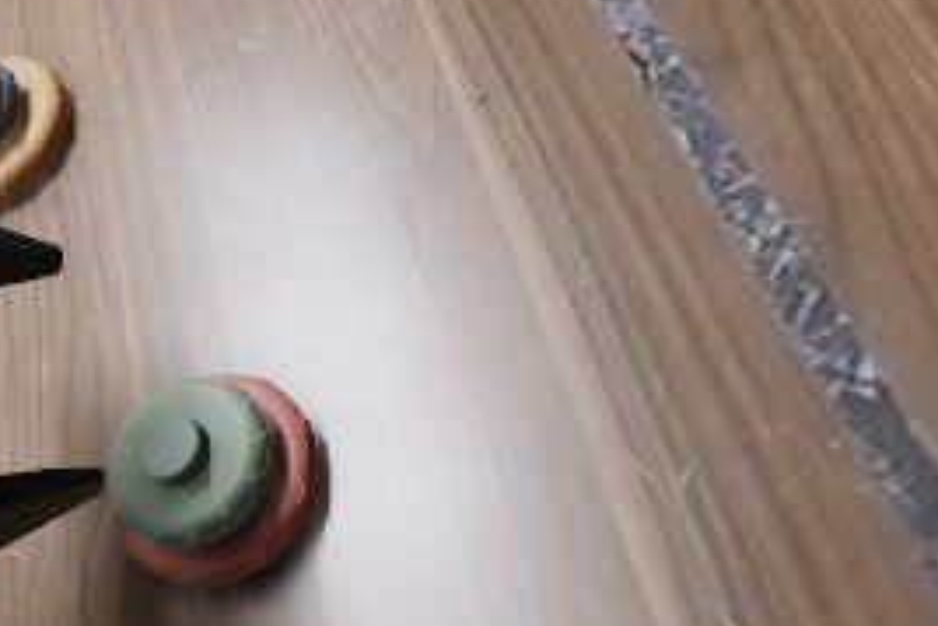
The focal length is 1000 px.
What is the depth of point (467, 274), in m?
0.407
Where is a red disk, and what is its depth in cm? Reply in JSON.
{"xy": [257, 550], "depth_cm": 36.9}
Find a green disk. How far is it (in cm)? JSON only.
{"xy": [183, 491], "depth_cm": 36.7}
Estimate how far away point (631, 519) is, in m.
0.342
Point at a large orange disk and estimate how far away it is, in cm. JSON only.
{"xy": [19, 173], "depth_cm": 50.9}
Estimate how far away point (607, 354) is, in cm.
37.1
